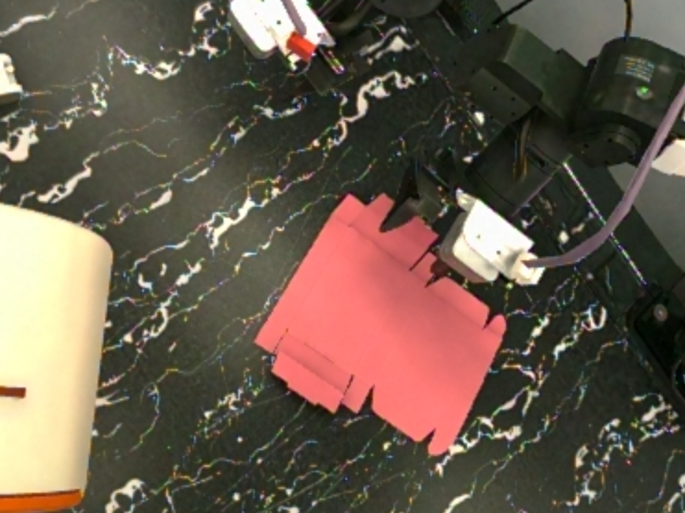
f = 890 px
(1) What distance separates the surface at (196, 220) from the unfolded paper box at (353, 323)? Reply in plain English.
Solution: The vector from the surface at (196, 220) to the unfolded paper box at (353, 323) has a length of 18.2 centimetres.
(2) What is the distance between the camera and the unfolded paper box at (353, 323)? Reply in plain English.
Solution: The z-distance from the camera to the unfolded paper box at (353, 323) is 87.5 centimetres.
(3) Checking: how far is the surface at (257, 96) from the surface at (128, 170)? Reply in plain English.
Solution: The surface at (128, 170) lies at a distance from the surface at (257, 96) of about 15.1 centimetres.
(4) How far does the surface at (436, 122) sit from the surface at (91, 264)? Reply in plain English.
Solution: The surface at (436, 122) lies at a distance from the surface at (91, 264) of about 48.0 centimetres.
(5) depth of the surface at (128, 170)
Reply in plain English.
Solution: The distance between the lens and the surface at (128, 170) is 81.3 centimetres.
